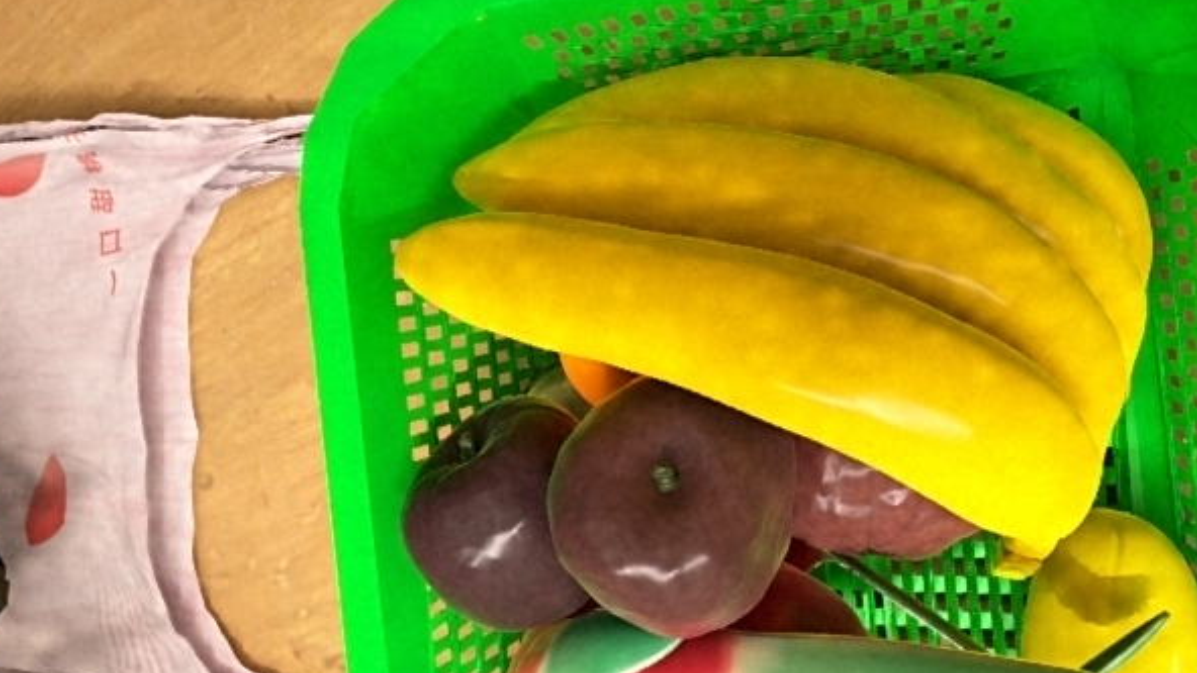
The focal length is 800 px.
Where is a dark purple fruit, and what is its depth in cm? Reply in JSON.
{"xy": [692, 471], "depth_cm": 17.6}
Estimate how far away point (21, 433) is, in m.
0.372
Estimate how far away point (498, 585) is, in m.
0.205
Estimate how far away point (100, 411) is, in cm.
36.3
